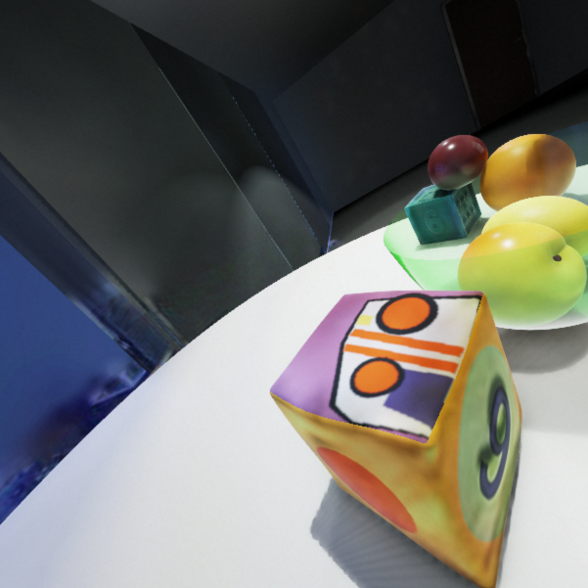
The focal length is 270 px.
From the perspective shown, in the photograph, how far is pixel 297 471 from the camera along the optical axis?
0.179 m

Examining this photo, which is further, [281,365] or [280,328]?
[280,328]

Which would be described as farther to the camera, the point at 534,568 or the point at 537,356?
the point at 537,356

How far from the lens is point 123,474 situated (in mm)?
291

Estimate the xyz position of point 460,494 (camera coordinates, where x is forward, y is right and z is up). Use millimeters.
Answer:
(83, 52, -63)

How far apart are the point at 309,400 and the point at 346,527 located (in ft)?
0.279

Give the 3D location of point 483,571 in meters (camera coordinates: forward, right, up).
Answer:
(0.093, 0.066, -0.097)

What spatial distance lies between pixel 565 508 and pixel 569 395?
0.052 meters

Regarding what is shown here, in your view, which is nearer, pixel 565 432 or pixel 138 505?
pixel 565 432

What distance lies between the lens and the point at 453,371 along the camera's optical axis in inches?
3.42

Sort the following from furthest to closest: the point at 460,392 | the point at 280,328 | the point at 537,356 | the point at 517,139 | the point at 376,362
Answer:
the point at 280,328
the point at 517,139
the point at 537,356
the point at 376,362
the point at 460,392

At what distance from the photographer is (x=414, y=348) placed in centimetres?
10.1

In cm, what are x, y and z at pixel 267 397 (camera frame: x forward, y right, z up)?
(26.0, -2.5, -10.2)

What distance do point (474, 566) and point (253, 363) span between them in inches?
10.36

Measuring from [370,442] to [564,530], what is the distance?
0.087m

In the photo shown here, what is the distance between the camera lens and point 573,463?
0.361 ft

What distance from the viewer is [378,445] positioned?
0.083 metres

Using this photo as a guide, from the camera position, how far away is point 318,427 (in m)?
0.102

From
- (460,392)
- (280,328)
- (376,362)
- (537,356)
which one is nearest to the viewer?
(460,392)

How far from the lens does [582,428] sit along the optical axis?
0.384 ft

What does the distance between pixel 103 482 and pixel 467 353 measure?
0.391 meters

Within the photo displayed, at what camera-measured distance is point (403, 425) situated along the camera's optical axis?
0.252 ft

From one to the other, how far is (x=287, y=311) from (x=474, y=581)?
322 millimetres
